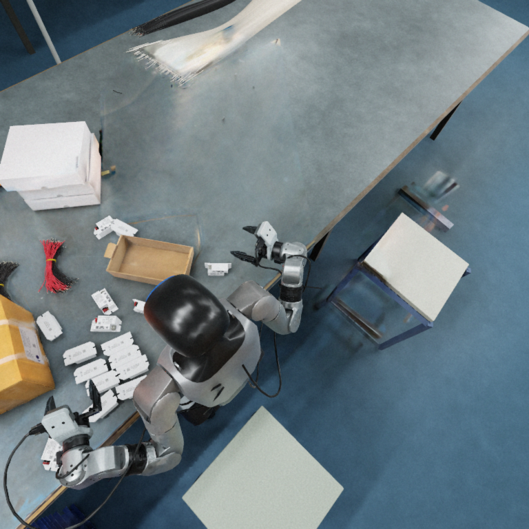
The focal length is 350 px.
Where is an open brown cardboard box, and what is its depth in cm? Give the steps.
Pixel: (140, 252)
Edges: (104, 253), (190, 268)
Apparent size = √((190 − 104)² + (268 − 253)²) = 87 px
Real size ≈ 26.0 cm
Depth = focal length × real size ÷ apparent size = 350 × 26.0 ÷ 87 = 104.6 cm
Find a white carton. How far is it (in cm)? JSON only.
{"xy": [23, 154], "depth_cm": 105.2}
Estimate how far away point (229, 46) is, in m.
1.56
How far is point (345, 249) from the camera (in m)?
2.09
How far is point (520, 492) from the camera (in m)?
1.61
